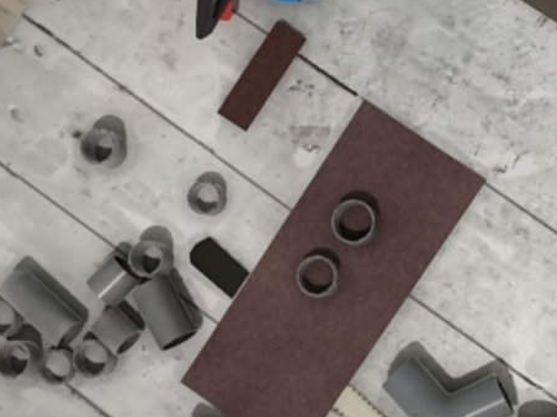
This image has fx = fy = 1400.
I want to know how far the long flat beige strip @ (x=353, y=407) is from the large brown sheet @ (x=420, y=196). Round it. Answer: Best guess: 0.15 m.
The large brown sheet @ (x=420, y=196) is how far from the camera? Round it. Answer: 0.93 m, roughly.
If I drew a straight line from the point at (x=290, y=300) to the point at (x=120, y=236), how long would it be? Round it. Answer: Somewhere around 0.13 m.
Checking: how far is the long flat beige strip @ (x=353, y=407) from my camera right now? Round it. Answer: 0.93 m, roughly.
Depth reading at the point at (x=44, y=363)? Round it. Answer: Around 0.99 m.
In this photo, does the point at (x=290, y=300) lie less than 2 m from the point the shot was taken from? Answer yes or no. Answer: yes
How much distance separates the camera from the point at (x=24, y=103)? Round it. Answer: 1.01 m from the camera.
